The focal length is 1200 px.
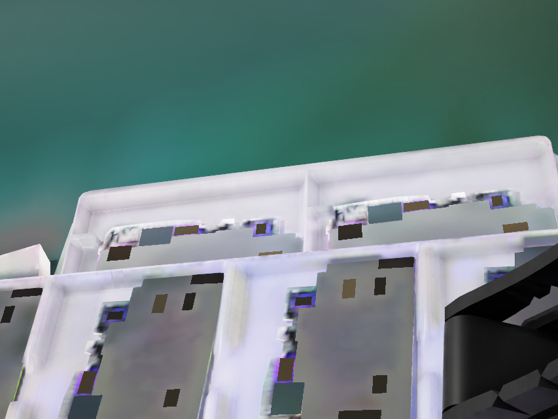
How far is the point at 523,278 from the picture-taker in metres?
0.269

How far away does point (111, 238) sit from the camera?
542 millimetres

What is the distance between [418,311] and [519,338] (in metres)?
0.173

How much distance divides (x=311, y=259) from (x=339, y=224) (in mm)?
40

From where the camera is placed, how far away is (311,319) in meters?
0.463

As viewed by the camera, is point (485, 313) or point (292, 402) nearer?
point (485, 313)

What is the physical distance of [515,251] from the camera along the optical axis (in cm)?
47.1

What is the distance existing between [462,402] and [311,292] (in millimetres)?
209

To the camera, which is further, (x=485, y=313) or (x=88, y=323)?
(x=88, y=323)

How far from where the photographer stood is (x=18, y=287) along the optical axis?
50.8 centimetres

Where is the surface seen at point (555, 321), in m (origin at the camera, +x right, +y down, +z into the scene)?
(0.065, 0.026, 0.282)

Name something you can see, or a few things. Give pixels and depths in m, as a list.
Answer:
- grey board (159, 355): 0.464 m

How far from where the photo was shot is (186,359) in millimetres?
460

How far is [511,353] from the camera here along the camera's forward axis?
0.913 feet

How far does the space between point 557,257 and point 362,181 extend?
0.283m

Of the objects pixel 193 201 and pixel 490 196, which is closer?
pixel 490 196

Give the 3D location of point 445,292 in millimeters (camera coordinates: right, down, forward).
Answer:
(64, 32, 463)

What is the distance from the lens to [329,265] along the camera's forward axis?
0.483 m
